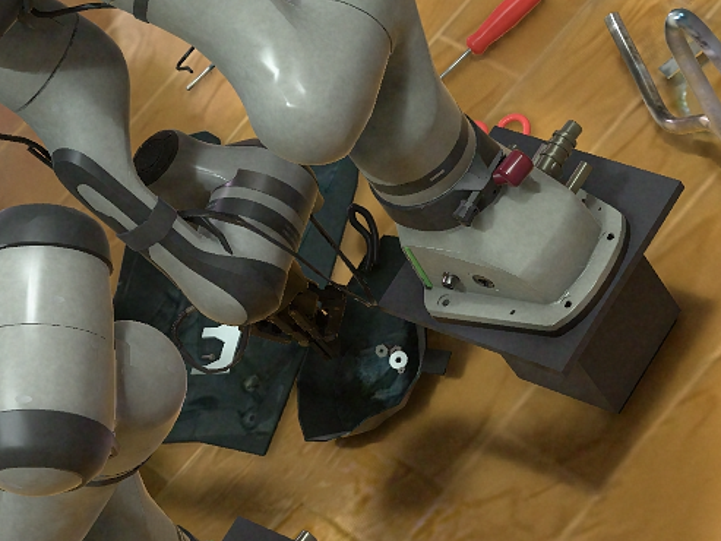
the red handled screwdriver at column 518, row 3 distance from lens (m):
3.16
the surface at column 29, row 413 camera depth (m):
1.98
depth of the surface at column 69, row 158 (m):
2.57
